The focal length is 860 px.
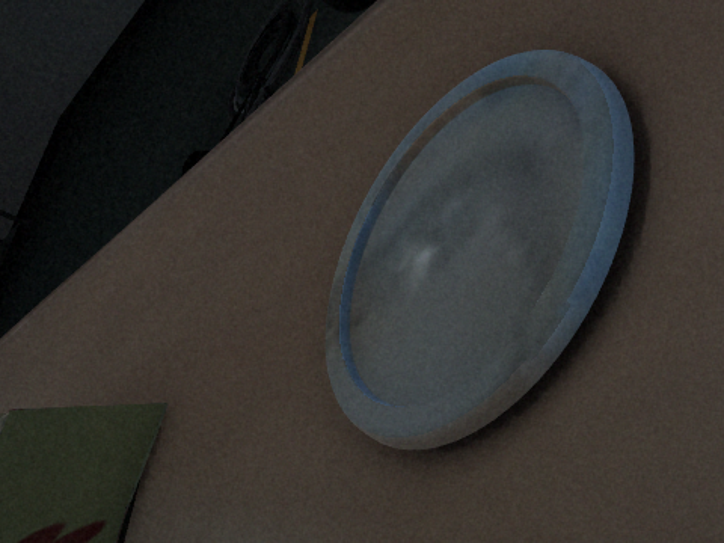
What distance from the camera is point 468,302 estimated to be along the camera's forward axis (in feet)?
0.444

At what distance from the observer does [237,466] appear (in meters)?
0.187

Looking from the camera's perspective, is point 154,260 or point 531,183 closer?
point 531,183

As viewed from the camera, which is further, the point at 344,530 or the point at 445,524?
the point at 344,530

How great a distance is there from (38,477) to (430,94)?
13.9cm

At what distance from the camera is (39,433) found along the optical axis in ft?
0.741

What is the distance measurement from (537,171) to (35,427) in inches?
6.13

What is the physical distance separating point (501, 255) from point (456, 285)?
0.010m

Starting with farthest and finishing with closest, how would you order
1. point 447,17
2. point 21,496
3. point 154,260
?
point 154,260, point 21,496, point 447,17

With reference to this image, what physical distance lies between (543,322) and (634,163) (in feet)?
0.090

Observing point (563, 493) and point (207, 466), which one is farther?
point (207, 466)

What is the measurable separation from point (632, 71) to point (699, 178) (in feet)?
0.091

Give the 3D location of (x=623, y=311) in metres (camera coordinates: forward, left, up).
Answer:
(0.112, -0.034, -0.005)

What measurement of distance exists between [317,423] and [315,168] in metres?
0.079

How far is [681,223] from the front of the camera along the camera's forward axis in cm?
11.0

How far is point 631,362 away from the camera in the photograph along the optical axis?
0.107 meters

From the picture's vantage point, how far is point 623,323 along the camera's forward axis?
111 millimetres

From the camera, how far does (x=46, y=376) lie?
0.382 metres

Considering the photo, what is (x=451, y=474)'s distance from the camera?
4.99 inches

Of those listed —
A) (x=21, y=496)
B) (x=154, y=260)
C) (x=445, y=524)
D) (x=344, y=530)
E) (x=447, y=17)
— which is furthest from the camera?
(x=154, y=260)

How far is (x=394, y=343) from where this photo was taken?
148mm

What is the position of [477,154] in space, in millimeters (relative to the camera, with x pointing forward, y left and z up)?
(151, -20, 21)

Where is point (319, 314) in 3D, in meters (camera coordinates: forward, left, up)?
(0.185, 0.009, -0.009)
